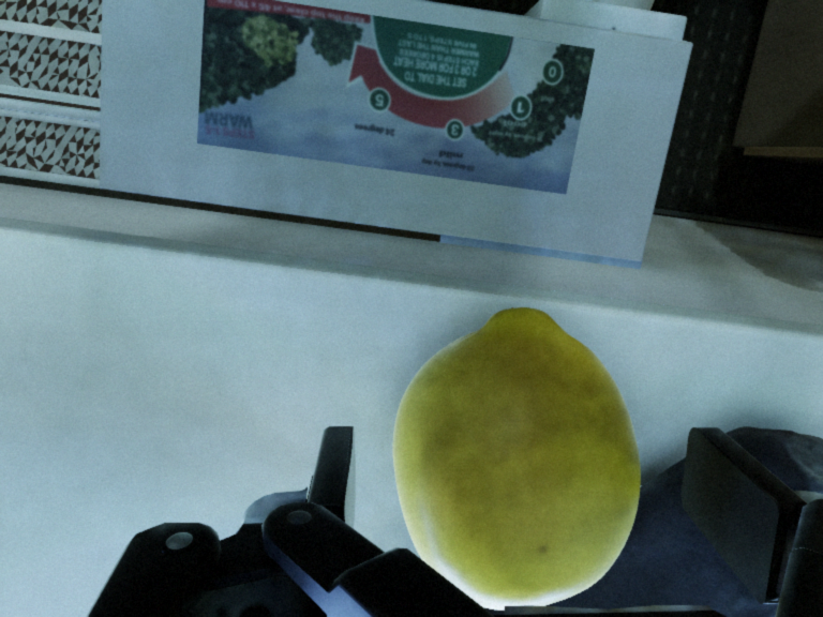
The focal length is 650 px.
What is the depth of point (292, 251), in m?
0.280
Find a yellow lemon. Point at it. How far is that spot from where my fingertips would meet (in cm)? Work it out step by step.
Where the fingertips would meet: at (512, 439), depth ≈ 16.7 cm
Yellow lemon: at (511, 431), depth ≈ 14.5 cm
Forward = object depth − fingertip depth = 14.5 − 16.7 = -2.2 cm
Right of the fingertips ≈ -0.4 cm
Down from the fingertips ≈ -0.6 cm
Distance = √(forward² + right² + down²) = √((-2.2)² + (-0.4)² + (-0.6)²) = 2.3 cm
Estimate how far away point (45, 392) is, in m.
0.203
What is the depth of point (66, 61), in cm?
33.5
